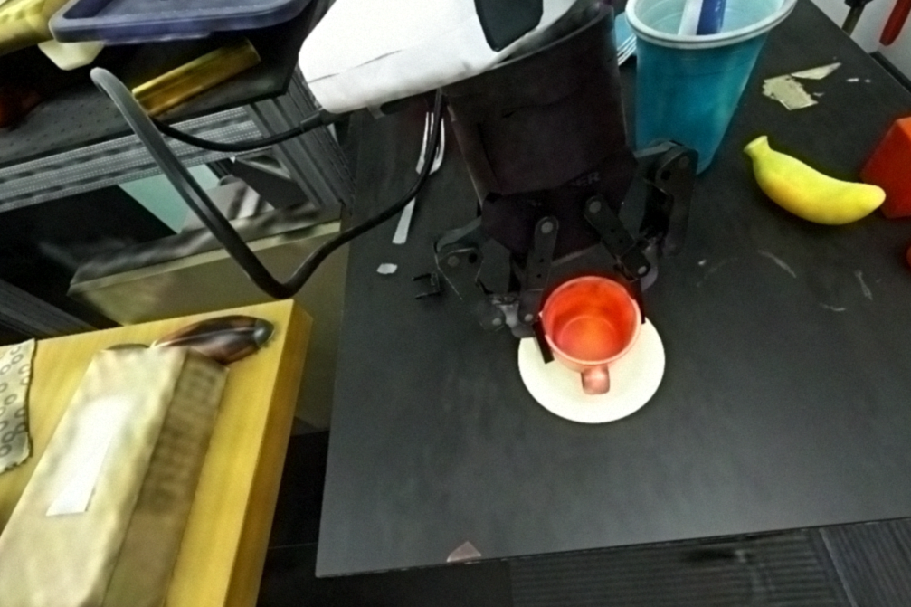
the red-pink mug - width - 0.058 m
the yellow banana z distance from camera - 0.308 m
